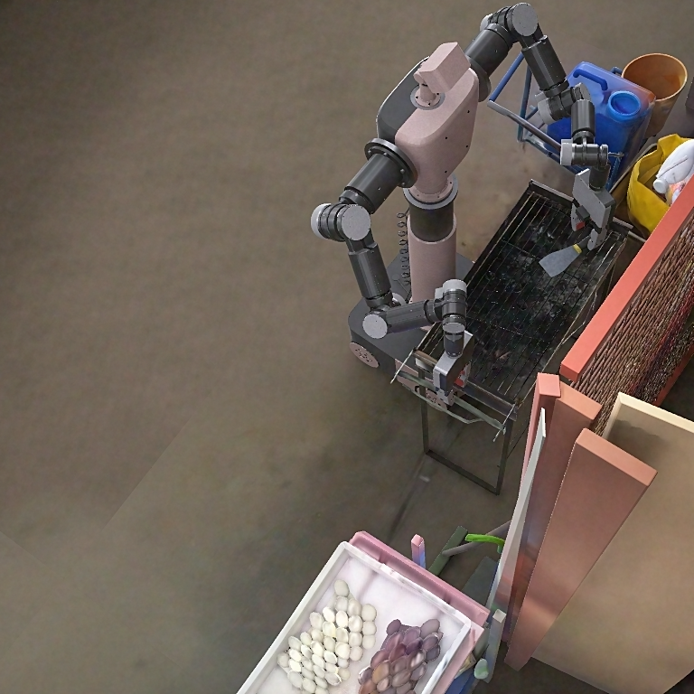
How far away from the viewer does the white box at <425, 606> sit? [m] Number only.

2.67

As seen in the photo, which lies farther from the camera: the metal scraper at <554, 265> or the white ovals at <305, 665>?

metal scraper

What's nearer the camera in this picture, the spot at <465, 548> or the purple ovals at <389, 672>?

purple ovals at <389, 672>

